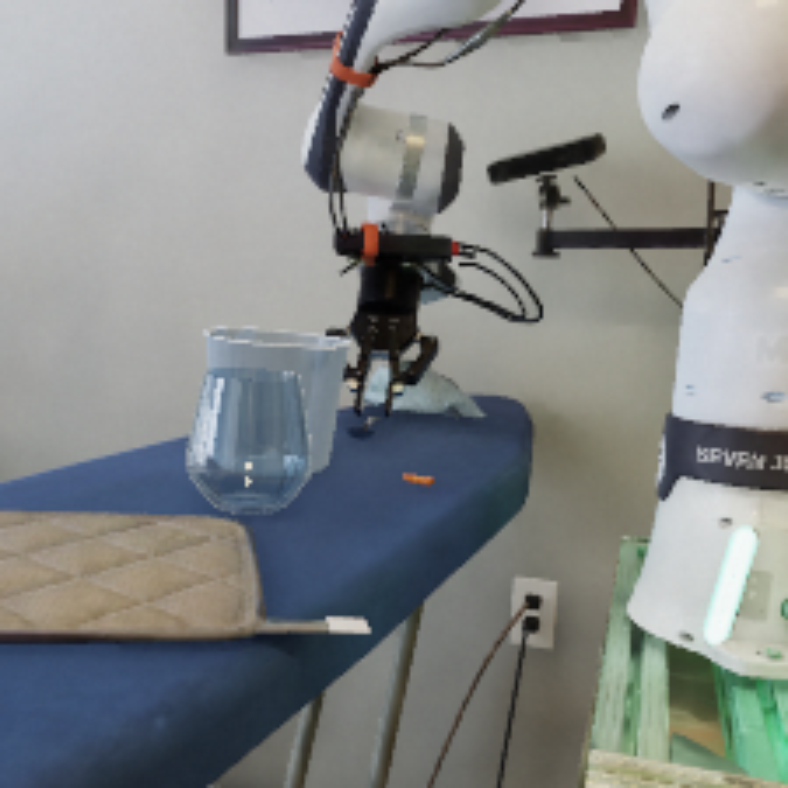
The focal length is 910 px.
the clear glass_width: 8.8 cm
depth order the clear glass vs the beige quilted pot holder - farther: The clear glass
d(the beige quilted pot holder at [89, 565], the clear glass at [232, 446]): 15.5 cm
